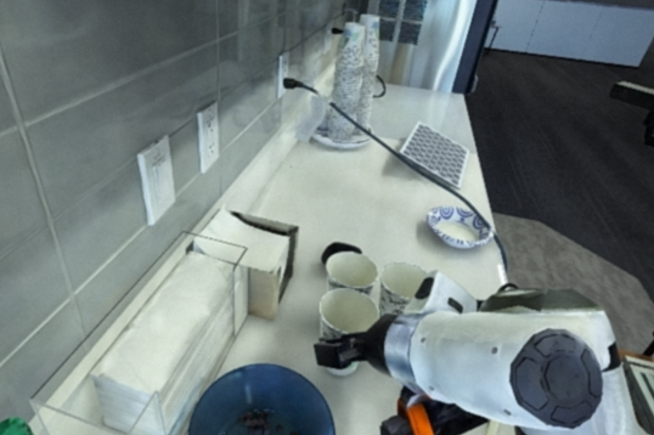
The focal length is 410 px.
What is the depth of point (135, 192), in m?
0.545
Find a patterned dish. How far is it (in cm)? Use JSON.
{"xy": [472, 232], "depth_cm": 98.1}
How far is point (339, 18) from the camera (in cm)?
174.7
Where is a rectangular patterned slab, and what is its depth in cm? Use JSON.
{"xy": [447, 159], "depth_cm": 127.2}
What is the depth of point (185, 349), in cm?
52.0
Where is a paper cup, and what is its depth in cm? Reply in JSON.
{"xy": [348, 275], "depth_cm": 73.0}
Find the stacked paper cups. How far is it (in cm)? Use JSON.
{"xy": [343, 75], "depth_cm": 122.9}
